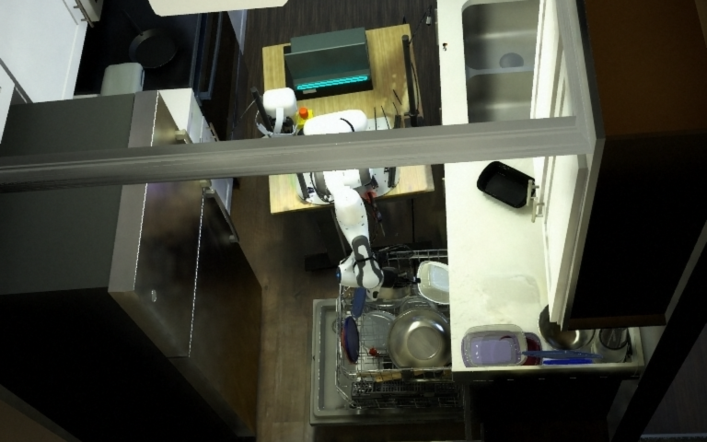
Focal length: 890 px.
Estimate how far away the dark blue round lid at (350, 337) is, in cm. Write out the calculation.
True span ≈ 19.0 cm
Opposite edges: (348, 316), (354, 362)
Apparent span = √((354 − 348)² + (362 − 316)²) = 46 px
Distance = focal length × true span / apparent span = 890 × 19.0 / 46 = 367.6 cm
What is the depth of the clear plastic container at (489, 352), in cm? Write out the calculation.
True span ≈ 22.0 cm
Opposite edges: (464, 346), (526, 344)
Apparent span = √((526 − 464)² + (346 − 344)²) = 62 px
Distance = focal length × true span / apparent span = 890 × 22.0 / 62 = 315.8 cm
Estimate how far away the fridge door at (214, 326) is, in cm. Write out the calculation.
True span ≈ 83.4 cm
Opposite edges: (211, 406), (221, 199)
Apparent span = √((221 − 211)² + (406 − 199)²) = 207 px
Distance = focal length × true span / apparent span = 890 × 83.4 / 207 = 358.6 cm
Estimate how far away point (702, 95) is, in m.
2.020
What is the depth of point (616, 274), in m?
2.467
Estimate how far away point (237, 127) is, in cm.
478.1
